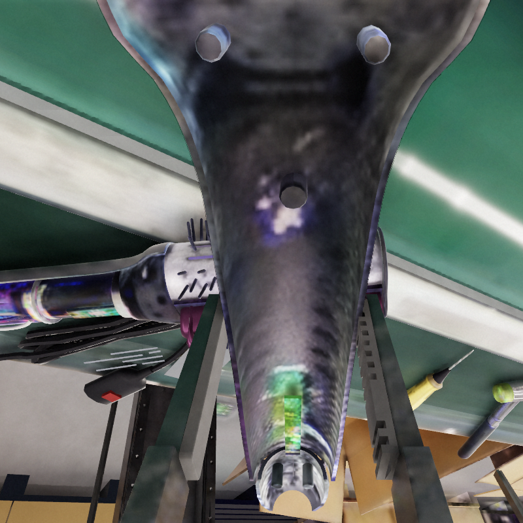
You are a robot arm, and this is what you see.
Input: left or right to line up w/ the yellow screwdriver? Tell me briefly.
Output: Right, no doubt.
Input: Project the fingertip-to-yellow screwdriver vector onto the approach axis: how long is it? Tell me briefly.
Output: About 20.3 centimetres, forward only.
